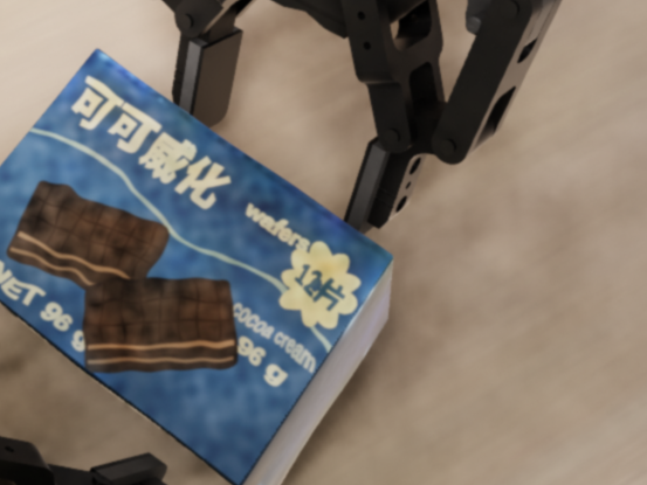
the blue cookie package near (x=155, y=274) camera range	0.32 m.
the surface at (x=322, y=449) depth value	0.36 m.
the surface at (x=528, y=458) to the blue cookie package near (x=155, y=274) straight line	0.15 m.
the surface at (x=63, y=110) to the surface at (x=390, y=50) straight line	0.11 m.
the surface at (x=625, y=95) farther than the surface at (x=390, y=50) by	0.11 m.
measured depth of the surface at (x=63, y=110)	0.34 m.
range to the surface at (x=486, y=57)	0.29 m.
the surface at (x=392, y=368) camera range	0.37 m.
